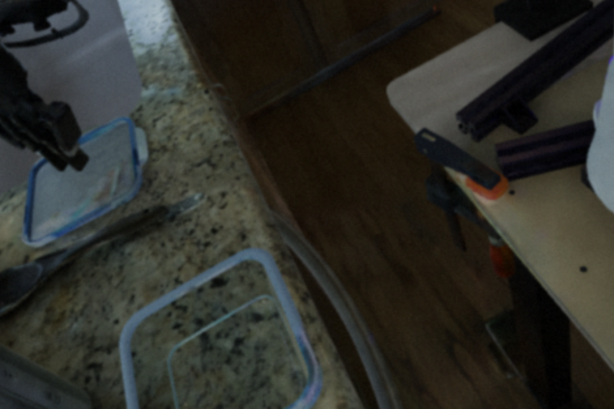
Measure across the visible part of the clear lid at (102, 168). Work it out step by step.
Physical size ~ 18.8 cm
Opposite edges: (24, 209), (147, 146)
Size in the image = sqrt((147 - 24)**2 + (209 - 146)**2) = 138 px
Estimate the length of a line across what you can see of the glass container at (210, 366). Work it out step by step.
Physical size ~ 15.5 cm
Opposite edges: (127, 405), (303, 324)
Size in the image = sqrt((303 - 127)**2 + (405 - 324)**2) = 194 px
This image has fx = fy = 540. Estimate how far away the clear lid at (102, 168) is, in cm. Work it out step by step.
Depth = focal length * physical size / size in the image = 540 * 18.8 / 138 = 73.6 cm
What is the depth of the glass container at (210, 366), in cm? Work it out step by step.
Depth = focal length * physical size / size in the image = 540 * 15.5 / 194 = 43.1 cm
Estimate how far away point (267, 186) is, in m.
1.442
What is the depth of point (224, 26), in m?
1.783
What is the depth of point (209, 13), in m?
1.739
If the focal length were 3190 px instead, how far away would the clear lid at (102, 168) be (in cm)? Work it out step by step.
Depth = focal length * physical size / size in the image = 3190 * 18.8 / 138 = 434.6 cm
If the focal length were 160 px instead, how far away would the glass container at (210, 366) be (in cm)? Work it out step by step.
Depth = focal length * physical size / size in the image = 160 * 15.5 / 194 = 12.8 cm
